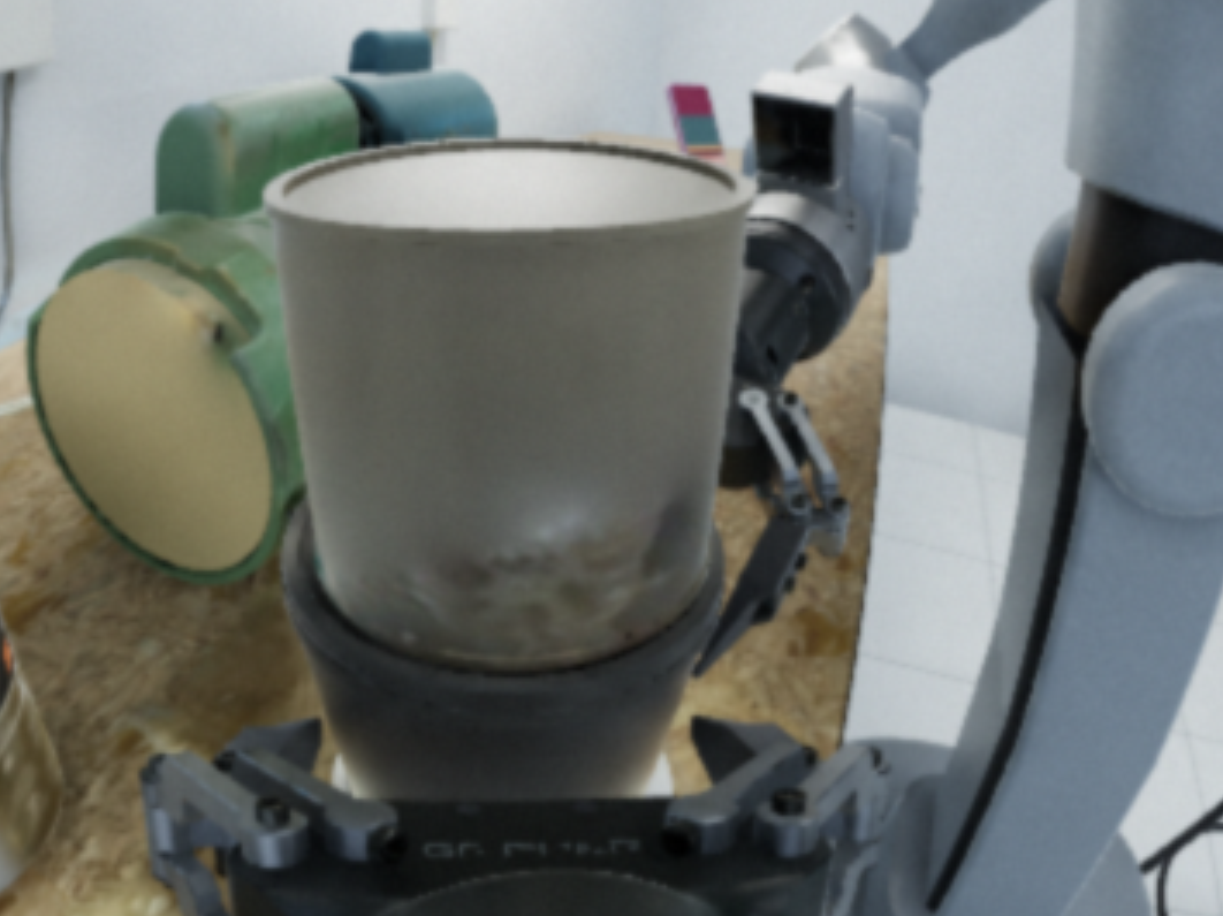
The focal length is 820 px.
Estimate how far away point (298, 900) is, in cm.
9.9
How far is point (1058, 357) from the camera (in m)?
0.455
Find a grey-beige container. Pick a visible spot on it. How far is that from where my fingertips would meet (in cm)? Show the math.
Where the fingertips would meet: at (506, 713), depth ≈ 22.7 cm
Grey-beige container: at (519, 330), depth ≈ 13.6 cm
Ahead = object depth - fingertip depth = 13.6 - 22.7 = -9.1 cm
Right of the fingertips ≈ 0.3 cm
Down from the fingertips ≈ -9.2 cm
Distance = sqrt(ahead^2 + right^2 + down^2) = sqrt((-9.1)^2 + 0.3^2 + (-9.2)^2) = 12.9 cm
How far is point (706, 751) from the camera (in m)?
0.200
